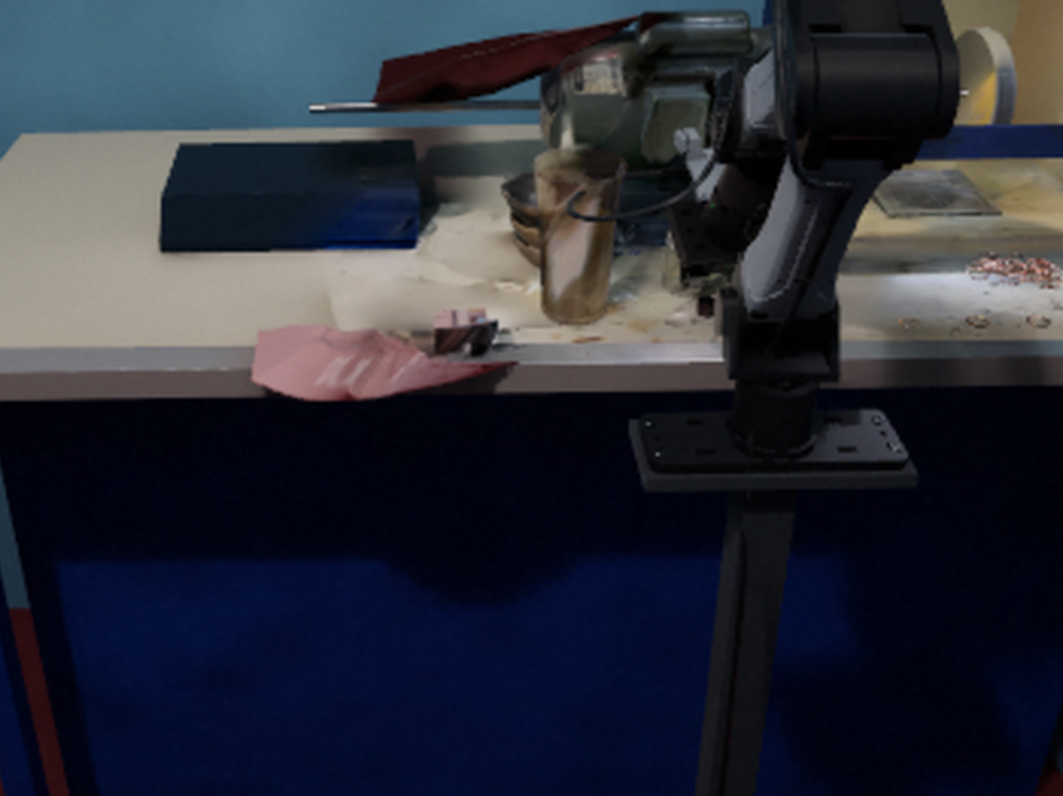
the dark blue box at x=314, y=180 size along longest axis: 0.28 meters
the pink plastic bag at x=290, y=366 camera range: 1.09 meters
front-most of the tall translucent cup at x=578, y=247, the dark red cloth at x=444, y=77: The tall translucent cup
